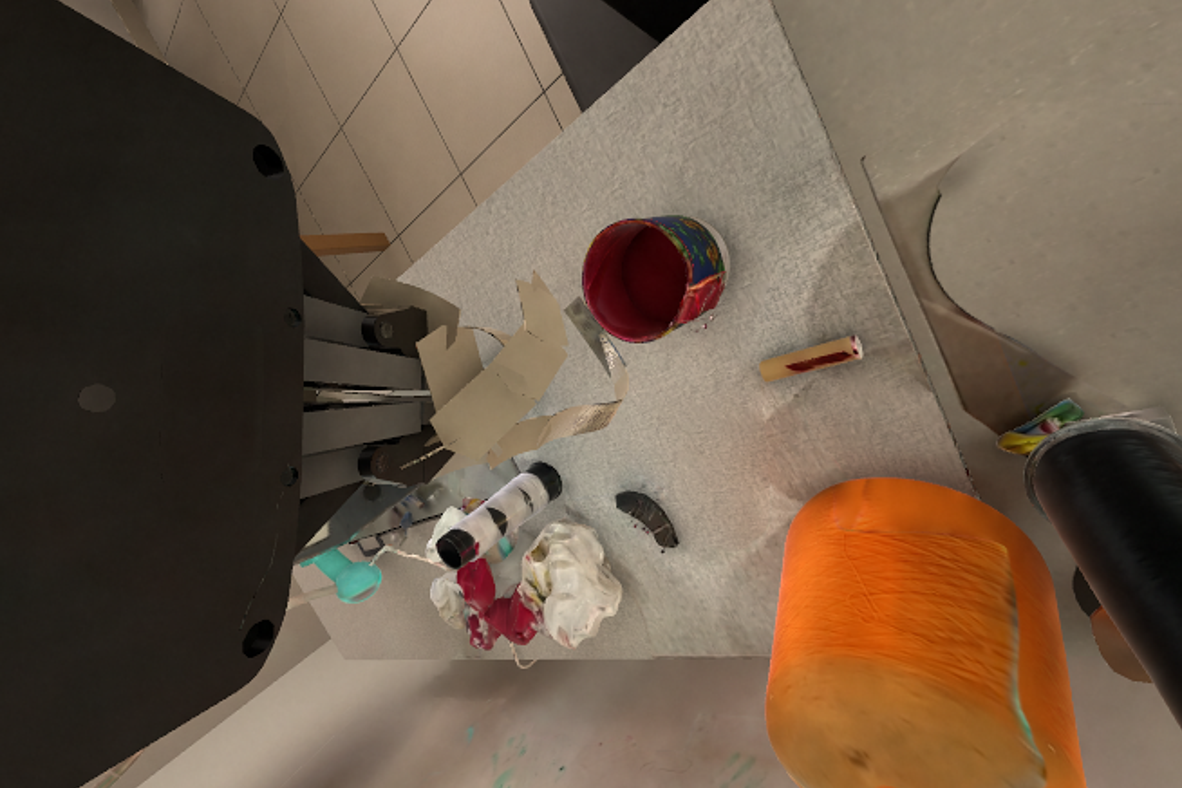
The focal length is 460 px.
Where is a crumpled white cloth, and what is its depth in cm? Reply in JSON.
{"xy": [564, 566], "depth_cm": 47.0}
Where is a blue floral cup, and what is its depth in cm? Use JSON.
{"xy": [647, 288], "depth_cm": 35.1}
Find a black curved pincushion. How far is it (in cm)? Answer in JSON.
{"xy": [660, 530], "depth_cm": 46.0}
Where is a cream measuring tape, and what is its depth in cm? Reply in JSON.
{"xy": [449, 364], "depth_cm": 12.6}
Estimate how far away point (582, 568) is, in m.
0.48
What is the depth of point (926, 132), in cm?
29.0
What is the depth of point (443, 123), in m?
1.36
